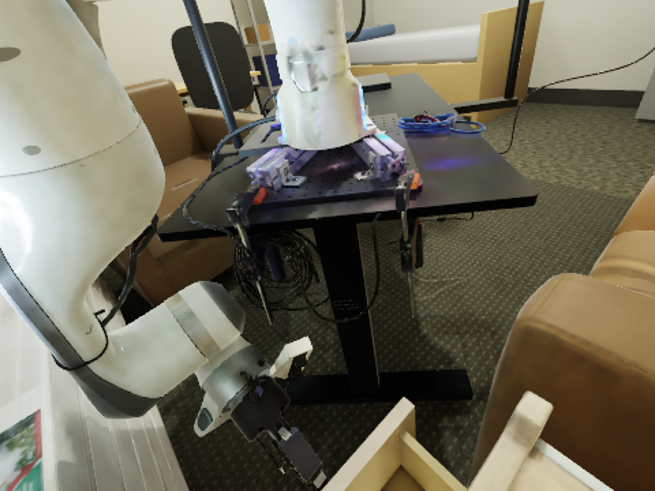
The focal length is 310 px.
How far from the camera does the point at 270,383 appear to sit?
1.474 ft

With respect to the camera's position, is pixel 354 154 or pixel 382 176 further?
pixel 354 154

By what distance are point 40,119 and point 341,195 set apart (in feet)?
1.170

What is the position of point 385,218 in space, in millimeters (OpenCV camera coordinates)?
(90, -40, 457)

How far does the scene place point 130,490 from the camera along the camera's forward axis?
486 mm

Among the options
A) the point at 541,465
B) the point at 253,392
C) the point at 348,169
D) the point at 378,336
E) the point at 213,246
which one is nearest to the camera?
the point at 541,465

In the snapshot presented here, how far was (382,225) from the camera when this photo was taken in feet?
5.863

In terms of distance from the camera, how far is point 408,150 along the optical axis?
592 mm

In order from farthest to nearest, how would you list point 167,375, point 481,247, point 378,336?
point 481,247, point 378,336, point 167,375

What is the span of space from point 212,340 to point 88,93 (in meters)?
0.282

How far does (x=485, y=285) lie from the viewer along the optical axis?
1.275 m

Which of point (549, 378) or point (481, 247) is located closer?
point (549, 378)

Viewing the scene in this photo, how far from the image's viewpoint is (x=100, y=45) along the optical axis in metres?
0.234

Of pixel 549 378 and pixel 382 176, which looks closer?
pixel 549 378

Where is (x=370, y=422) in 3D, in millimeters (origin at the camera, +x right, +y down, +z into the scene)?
(138, 541, 929)

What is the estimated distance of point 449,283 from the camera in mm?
1326

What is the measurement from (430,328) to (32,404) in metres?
1.080

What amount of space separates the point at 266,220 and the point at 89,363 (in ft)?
0.893

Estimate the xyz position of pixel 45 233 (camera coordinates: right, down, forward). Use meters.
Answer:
(-0.194, -0.008, 0.226)

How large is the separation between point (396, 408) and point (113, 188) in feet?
1.384

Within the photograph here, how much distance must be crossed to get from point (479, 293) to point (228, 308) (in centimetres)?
114.9

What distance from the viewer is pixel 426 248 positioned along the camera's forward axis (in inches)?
60.79

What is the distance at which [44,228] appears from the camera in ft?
0.733
